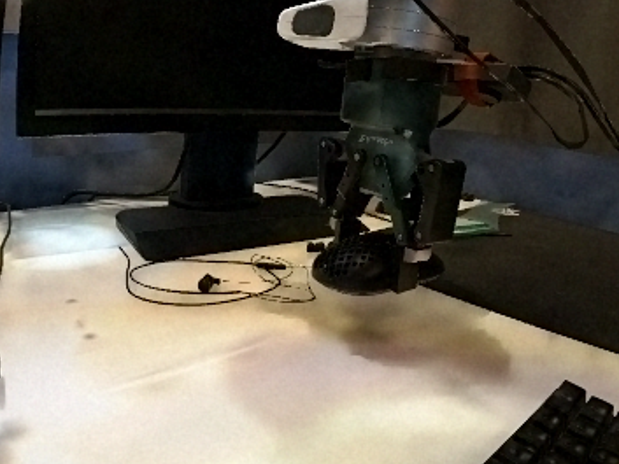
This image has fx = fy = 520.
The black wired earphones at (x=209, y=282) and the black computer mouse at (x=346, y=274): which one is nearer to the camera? the black computer mouse
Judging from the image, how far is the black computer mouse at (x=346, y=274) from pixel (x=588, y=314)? 252mm
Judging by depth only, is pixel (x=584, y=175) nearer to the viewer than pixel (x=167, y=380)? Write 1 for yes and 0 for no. 0
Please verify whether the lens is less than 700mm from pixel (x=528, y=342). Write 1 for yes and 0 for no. 1
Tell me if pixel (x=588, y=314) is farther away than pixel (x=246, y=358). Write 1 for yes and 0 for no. 1
